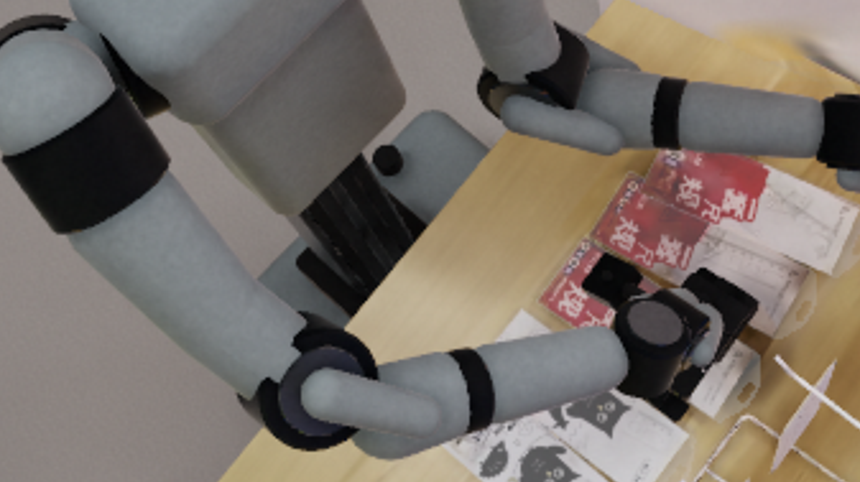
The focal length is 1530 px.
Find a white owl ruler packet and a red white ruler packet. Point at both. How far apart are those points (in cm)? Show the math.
White owl ruler packet: at (524, 445), depth ~ 148.6 cm
Red white ruler packet: at (690, 179), depth ~ 157.2 cm
Offset in the image plane ~ 30.6 cm
Depth offset = 157.2 - 148.6 = 8.6 cm
Distance = sqrt(offset in the image plane**2 + depth offset**2) = sqrt(30.6**2 + 8.6**2) = 31.8 cm
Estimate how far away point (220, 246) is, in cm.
102.4
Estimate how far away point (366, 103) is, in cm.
137.5
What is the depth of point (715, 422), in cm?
148.6
